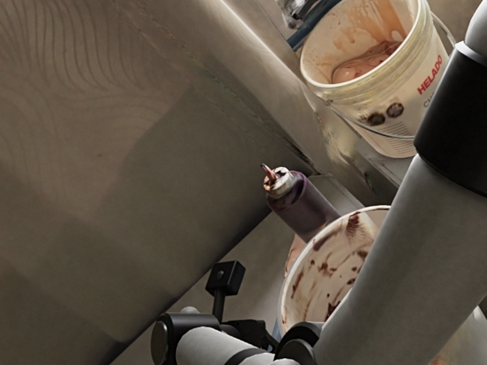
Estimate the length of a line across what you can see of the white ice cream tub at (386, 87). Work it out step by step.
Real span ≈ 18.7 cm
Edge pixels: (342, 116), (432, 12)
Apparent span = √((432 - 342)² + (116 - 12)²) = 138 px
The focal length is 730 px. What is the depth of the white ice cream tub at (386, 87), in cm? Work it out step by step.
Distance from the camera = focal length · real span / apparent span = 730 · 18.7 / 138 = 98.9 cm
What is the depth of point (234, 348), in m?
0.639
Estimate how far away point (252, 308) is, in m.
1.118
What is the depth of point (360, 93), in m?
0.990
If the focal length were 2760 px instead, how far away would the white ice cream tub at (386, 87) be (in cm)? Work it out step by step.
Distance from the camera = focal length · real span / apparent span = 2760 · 18.7 / 138 = 374.0 cm
